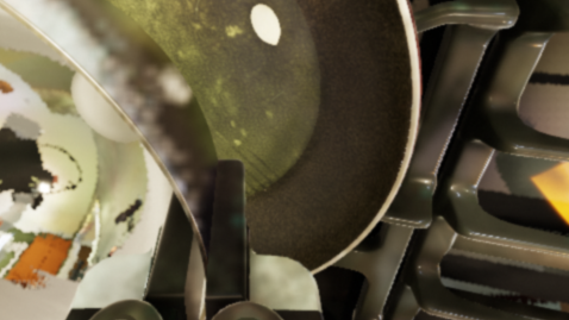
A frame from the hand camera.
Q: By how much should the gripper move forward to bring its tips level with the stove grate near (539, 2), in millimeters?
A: 70 mm
